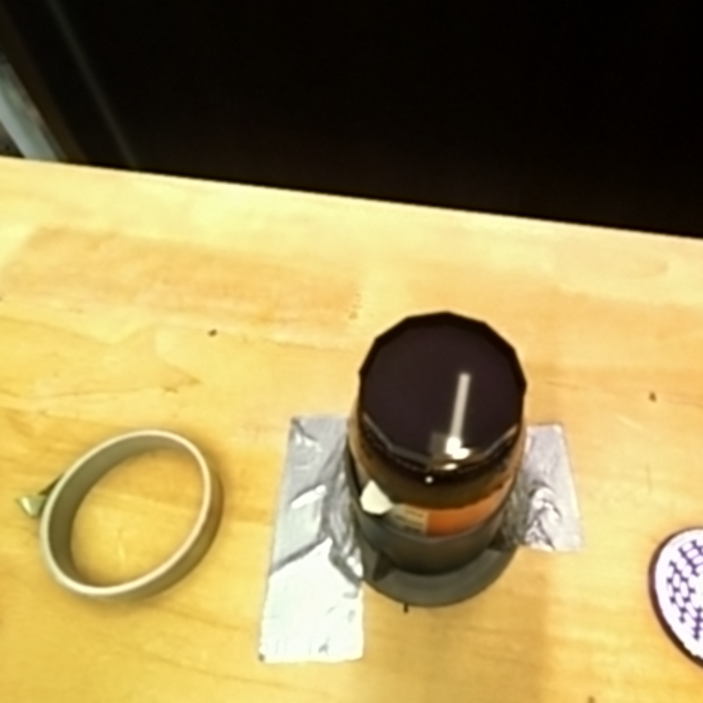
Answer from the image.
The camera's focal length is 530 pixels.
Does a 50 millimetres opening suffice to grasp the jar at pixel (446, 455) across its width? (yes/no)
No.
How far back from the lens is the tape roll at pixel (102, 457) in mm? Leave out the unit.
292
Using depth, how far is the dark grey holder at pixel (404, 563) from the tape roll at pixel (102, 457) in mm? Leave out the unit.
176
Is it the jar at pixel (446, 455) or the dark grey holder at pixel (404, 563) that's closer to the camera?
jar
